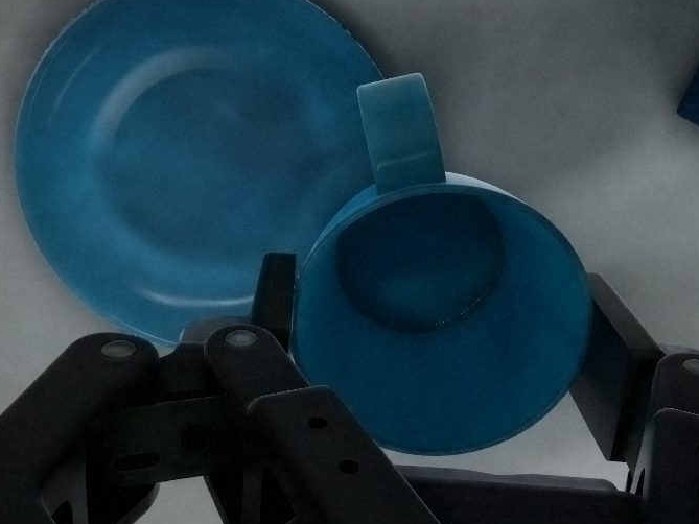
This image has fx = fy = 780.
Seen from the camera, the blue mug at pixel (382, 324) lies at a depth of 7.6 inches.
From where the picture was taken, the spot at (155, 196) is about 7.8 inches away.
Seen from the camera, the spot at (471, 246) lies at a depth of 7.3 inches.
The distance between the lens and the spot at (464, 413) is 6.7 inches.
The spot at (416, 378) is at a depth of 7.1 inches.
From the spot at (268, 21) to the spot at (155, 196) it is 2.1 inches.
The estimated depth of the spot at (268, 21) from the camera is 7.1 inches.
